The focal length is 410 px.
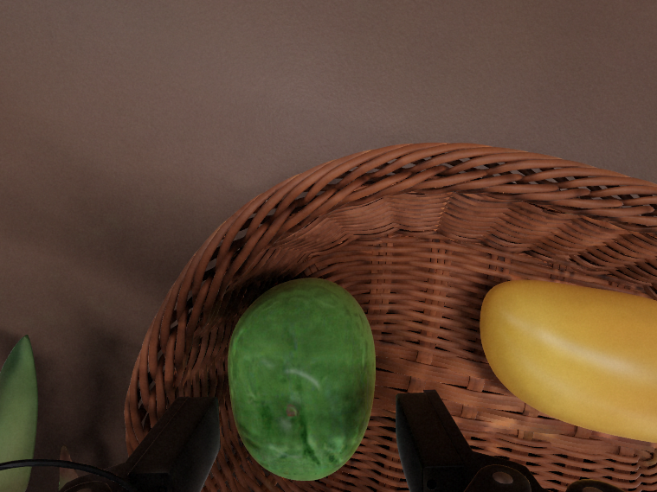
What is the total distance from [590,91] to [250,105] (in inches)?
7.15

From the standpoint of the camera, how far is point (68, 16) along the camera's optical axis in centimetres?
21.3

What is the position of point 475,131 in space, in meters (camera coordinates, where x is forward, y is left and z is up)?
(0.218, -0.079, 0.061)

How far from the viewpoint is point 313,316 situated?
0.505 ft

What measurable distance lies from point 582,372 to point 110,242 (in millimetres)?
236

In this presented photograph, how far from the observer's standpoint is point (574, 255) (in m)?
0.20

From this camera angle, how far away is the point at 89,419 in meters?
0.24

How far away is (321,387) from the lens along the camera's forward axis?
0.14m

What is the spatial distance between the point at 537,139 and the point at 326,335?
0.16 metres

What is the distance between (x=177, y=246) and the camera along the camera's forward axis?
8.88 inches

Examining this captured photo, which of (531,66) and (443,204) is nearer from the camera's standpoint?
(443,204)

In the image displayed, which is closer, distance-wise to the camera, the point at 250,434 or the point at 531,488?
the point at 531,488

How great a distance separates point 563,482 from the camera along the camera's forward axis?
0.726 ft

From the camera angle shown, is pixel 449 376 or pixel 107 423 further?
pixel 107 423

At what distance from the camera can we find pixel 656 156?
21.9cm

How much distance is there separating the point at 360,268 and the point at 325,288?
0.04 metres

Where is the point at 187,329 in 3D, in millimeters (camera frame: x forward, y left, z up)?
(155, 53, -31)
